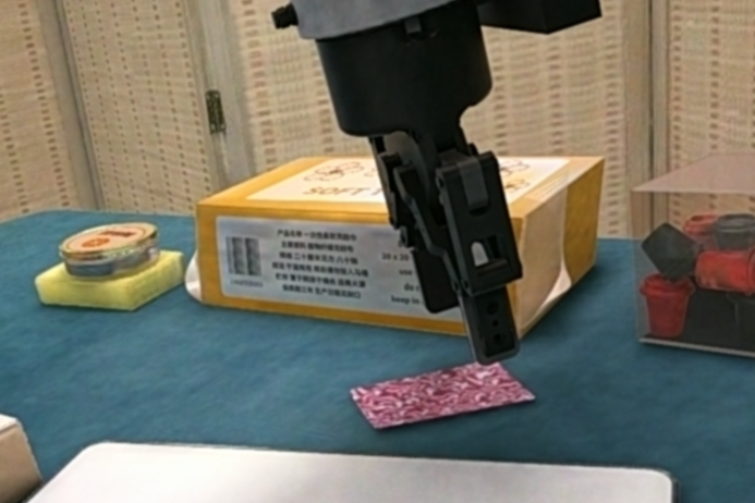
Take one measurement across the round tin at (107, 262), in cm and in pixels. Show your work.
True size ≈ 7.3 cm
Edges: (66, 271), (159, 252)
Size in the image = √((159 − 66)² + (271 − 252)²) = 95 px
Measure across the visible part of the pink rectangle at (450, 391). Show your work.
True size ≈ 8.4 cm
Edges: (360, 408), (515, 379)
Size in the image = √((515 − 360)² + (408 − 379)²) = 158 px
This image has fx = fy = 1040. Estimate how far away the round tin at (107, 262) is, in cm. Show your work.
Distance = focal length × true size ÷ size in the image = 1040 × 7.3 ÷ 95 = 79.9 cm
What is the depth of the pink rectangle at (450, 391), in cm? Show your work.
Distance = focal length × true size ÷ size in the image = 1040 × 8.4 ÷ 158 = 55.3 cm
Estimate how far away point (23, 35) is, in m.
1.55
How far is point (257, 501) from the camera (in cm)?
46.7
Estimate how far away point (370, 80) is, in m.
0.46
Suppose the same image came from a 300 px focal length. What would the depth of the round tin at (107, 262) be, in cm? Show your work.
Distance = focal length × true size ÷ size in the image = 300 × 7.3 ÷ 95 = 23.1 cm
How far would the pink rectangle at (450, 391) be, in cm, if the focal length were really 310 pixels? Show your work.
Distance = focal length × true size ÷ size in the image = 310 × 8.4 ÷ 158 = 16.5 cm
